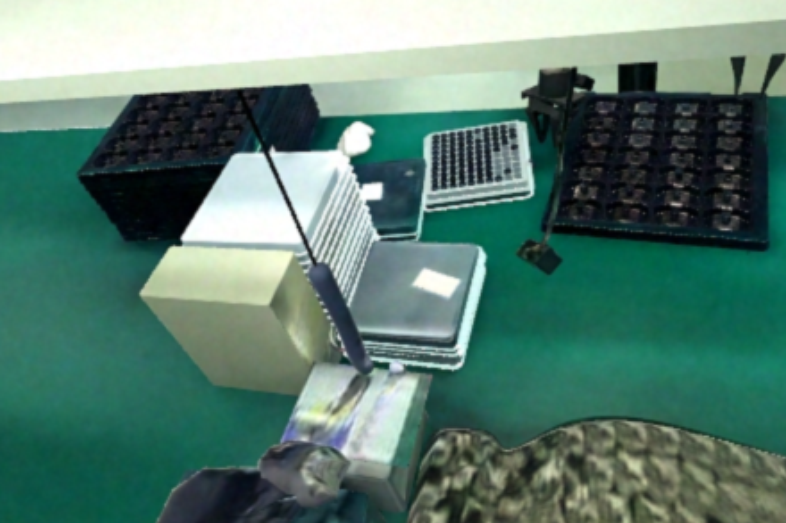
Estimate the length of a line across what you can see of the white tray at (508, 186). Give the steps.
Physical size ≈ 21.2 cm
Opposite edges: (425, 172), (530, 158)
Size in pixels = √((530 − 425)² + (172 − 158)²) = 106 px
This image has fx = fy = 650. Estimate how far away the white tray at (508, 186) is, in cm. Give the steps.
Depth = focal length × physical size / size in pixels = 650 × 21.2 / 106 = 130.0 cm
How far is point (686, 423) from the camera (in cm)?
88.1
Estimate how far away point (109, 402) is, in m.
1.13
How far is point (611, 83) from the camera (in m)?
2.68
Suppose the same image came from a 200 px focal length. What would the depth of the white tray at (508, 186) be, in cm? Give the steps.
Depth = focal length × physical size / size in pixels = 200 × 21.2 / 106 = 40.0 cm
